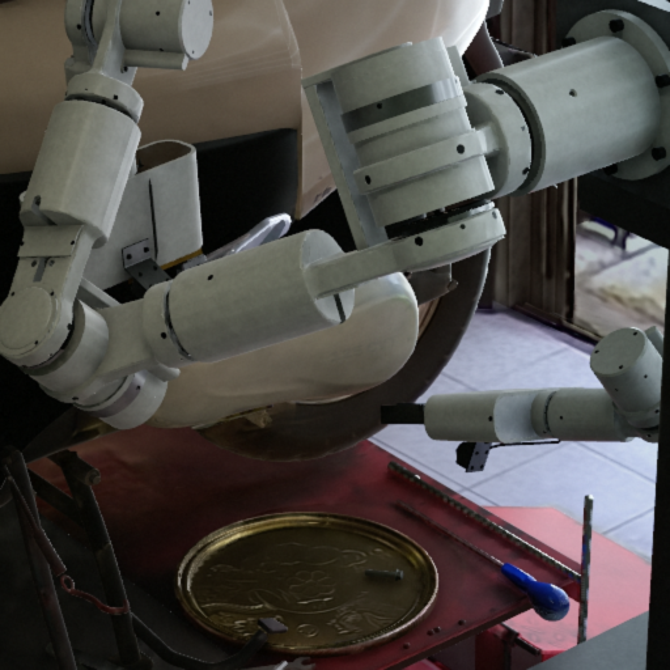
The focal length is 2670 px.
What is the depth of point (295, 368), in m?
2.595
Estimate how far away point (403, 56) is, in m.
1.858
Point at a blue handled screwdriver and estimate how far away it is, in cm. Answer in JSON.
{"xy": [559, 605], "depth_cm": 266.7}
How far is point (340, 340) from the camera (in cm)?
261.6
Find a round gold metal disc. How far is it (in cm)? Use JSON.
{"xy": [287, 579], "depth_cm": 273.8}
